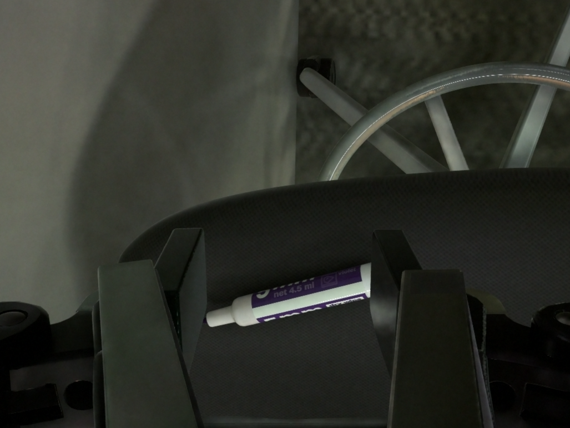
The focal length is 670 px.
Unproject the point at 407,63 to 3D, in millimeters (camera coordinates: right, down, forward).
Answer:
(194, -238, 1059)

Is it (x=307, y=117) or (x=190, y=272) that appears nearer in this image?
(x=190, y=272)

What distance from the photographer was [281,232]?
1.253 ft

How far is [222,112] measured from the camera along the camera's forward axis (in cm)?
76.5

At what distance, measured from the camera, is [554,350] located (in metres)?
0.107

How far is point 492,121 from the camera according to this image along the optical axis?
1062mm

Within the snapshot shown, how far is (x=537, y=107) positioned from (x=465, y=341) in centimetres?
89.5

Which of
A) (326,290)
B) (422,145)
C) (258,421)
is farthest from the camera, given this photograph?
(422,145)

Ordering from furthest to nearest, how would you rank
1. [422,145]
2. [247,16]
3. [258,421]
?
[422,145] → [247,16] → [258,421]

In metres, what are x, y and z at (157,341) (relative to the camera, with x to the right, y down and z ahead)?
(-0.017, 0.017, 0.087)

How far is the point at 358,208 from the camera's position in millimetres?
376

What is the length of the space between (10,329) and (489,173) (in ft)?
1.021

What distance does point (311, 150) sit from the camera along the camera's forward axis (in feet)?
3.800

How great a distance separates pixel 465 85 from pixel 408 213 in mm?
478

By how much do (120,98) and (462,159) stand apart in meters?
0.483

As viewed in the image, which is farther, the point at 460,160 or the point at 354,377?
the point at 460,160

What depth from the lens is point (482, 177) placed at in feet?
1.209

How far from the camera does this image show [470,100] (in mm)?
1058

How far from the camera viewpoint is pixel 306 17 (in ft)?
3.509

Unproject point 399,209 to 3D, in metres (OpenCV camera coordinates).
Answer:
(0.063, -0.002, 0.369)

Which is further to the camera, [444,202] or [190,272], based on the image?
[444,202]

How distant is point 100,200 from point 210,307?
16.6cm

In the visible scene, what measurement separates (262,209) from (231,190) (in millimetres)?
445
